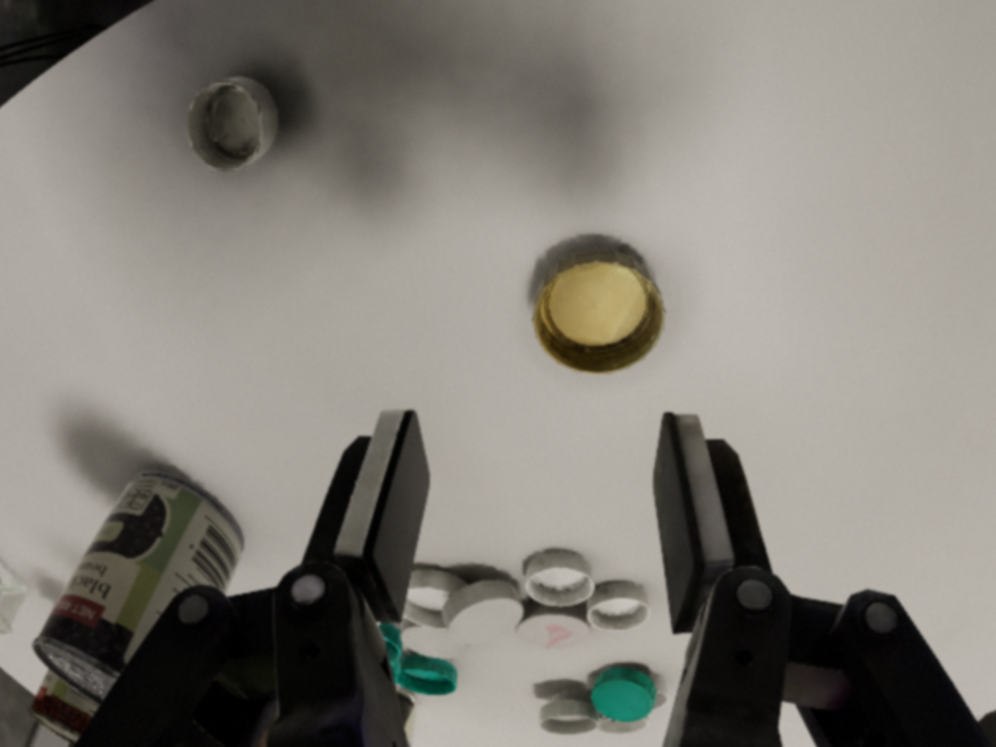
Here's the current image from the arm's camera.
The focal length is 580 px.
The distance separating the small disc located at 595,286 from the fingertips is 76 millimeters.
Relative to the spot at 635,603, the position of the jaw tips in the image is higher.
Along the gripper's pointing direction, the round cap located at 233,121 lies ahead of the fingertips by 76 millimeters.
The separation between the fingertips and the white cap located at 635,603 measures 199 millimeters.
